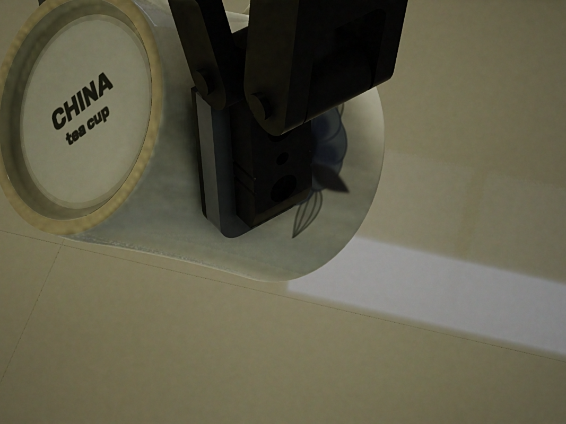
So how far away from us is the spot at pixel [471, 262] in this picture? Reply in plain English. About 1.77 metres from the camera.
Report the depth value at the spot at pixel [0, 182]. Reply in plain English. 0.31 metres from the camera.
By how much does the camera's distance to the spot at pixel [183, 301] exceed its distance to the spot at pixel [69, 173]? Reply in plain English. The spot at pixel [183, 301] sits 1.41 metres further back.
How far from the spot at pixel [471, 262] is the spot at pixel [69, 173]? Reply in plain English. 1.50 metres
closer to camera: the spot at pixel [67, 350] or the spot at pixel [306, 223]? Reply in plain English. The spot at pixel [306, 223], by the look of it.
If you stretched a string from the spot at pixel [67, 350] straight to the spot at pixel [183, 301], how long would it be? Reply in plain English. It comes to 0.15 metres.
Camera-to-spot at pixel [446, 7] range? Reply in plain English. About 2.05 metres from the camera.
